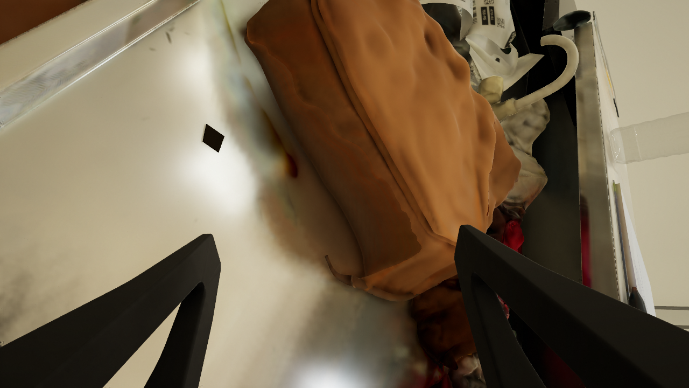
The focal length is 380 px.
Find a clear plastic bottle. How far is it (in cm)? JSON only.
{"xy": [660, 137], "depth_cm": 55.7}
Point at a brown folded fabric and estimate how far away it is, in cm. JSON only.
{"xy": [400, 104], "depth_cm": 35.1}
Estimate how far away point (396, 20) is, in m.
0.383
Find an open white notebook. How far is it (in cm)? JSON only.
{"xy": [637, 267], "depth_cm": 49.8}
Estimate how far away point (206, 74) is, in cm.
32.6
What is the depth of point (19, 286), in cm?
21.1
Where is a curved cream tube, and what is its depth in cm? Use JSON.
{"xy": [535, 96], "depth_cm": 69.3}
